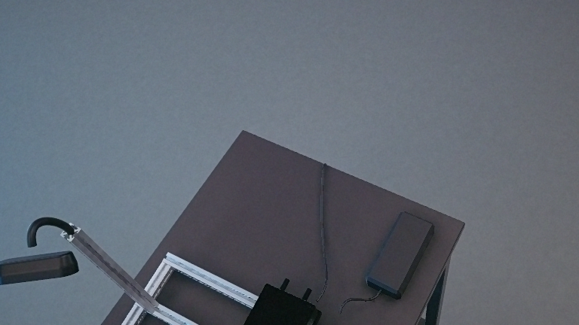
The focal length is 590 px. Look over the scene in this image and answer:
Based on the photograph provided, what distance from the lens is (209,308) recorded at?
0.994 metres

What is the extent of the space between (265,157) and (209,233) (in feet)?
0.610

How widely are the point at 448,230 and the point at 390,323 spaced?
7.51 inches

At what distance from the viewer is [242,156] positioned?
1152 mm

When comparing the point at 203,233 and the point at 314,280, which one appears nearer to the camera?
the point at 314,280

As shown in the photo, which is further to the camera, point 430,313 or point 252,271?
point 430,313

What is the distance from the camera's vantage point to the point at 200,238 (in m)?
1.069

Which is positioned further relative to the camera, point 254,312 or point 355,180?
point 355,180

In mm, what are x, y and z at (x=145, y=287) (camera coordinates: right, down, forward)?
(-255, 220, 1035)

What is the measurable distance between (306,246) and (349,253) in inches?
3.01

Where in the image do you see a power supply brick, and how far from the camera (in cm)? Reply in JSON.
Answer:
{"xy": [402, 259], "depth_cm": 94.9}

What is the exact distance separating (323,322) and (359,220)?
0.630 feet

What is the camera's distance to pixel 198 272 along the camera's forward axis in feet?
3.307

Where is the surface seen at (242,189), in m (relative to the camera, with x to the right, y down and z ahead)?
(-0.089, 0.052, 1.110)

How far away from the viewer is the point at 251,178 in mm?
1121

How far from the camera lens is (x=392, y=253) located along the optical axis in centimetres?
95.8

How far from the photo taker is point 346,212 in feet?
3.444

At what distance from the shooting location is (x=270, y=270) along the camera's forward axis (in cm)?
101.4
